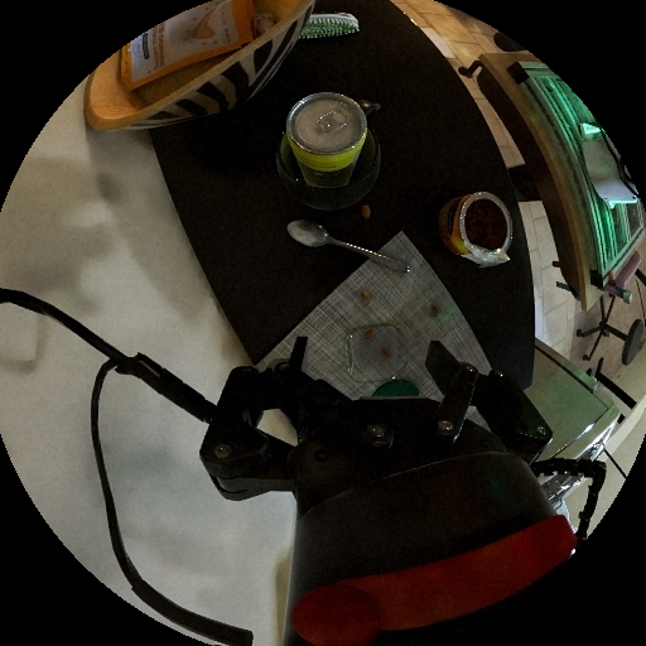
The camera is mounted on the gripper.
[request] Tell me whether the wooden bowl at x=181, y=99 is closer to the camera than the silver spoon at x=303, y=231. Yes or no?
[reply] yes
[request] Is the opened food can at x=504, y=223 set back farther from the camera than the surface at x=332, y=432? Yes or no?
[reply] yes
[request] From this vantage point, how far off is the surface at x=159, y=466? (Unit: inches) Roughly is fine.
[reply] approximately 6 inches
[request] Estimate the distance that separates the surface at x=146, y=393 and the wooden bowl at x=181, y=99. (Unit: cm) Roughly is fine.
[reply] approximately 27 centimetres
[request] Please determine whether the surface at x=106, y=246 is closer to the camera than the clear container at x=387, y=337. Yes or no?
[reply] yes
